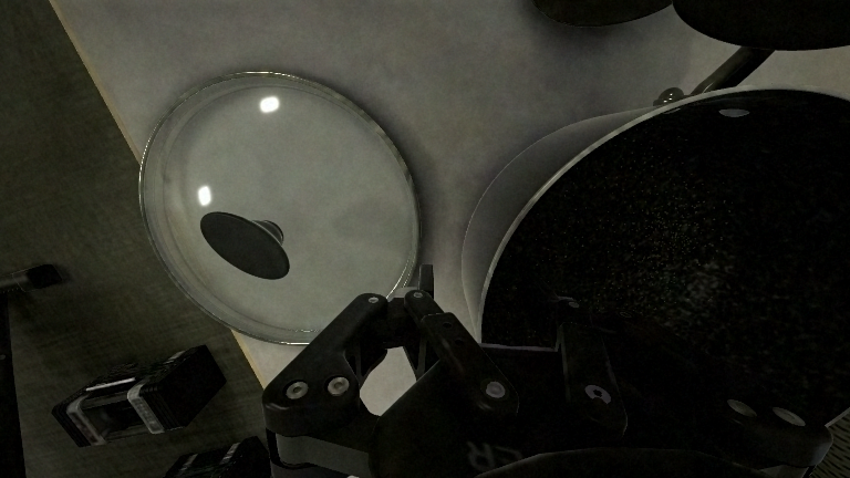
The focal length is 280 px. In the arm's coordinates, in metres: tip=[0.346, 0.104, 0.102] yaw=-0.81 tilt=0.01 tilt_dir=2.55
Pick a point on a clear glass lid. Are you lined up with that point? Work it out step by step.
Clear glass lid: pixel (263, 148)
Where the gripper would land: (463, 245)
Offset right in the picture ≈ -0.152 m
Offset up in the picture ≈ 0.068 m
Picture right, in the arm's axes = (cos(yaw), sin(yaw)) = (cos(-0.81), sin(-0.81)) = (0.689, -0.724)
Picture up, in the arm's axes = (-sin(yaw), cos(yaw)) = (0.724, 0.689)
Move = offset right · picture right + offset up · picture up = -0.152 · (0.689, -0.724) + 0.068 · (0.724, 0.689) = (-0.055, 0.157) m
Goal = tip + move = (0.346, 0.104) + (-0.055, 0.157) = (0.291, 0.261) m
Length of the move = √((-0.055)² + 0.157²) = 0.166 m
Lined up (within 0.02 m)? 0.166 ≥ 0.02, so no
